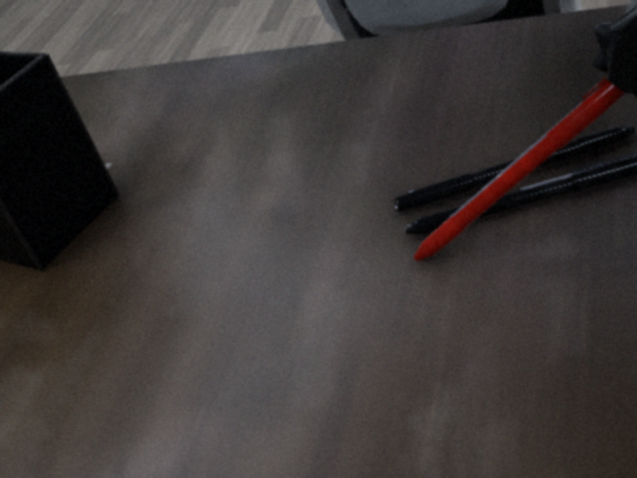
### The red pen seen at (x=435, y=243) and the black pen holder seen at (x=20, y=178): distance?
Best guess: 273 millimetres.

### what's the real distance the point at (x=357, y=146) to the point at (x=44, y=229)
About 221 millimetres apart.

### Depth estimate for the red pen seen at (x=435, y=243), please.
It's 474 millimetres away.

